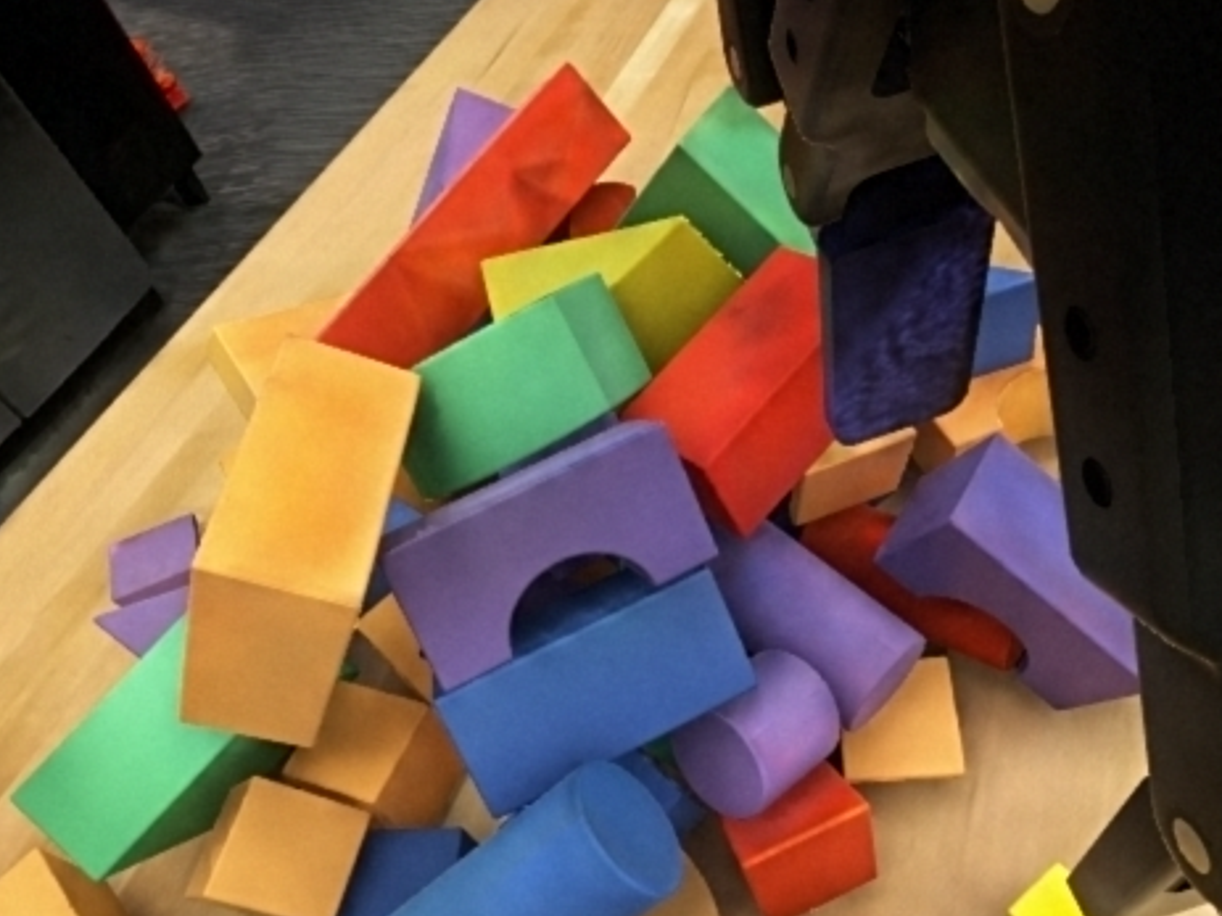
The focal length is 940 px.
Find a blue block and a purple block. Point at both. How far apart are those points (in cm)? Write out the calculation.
Blue block: at (566, 706), depth: about 23.3 cm
Purple block: at (481, 550), depth: about 22.3 cm
Offset across the image: about 4.3 cm
Depth offset = 23.3 - 22.3 = 1.0 cm
Straight-line distance = sqrt(offset across the image^2 + depth offset^2) = sqrt(4.3^2 + 1.0^2) = 4.4 cm
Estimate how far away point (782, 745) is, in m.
0.247
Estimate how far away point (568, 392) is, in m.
0.256
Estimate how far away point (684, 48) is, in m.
0.621
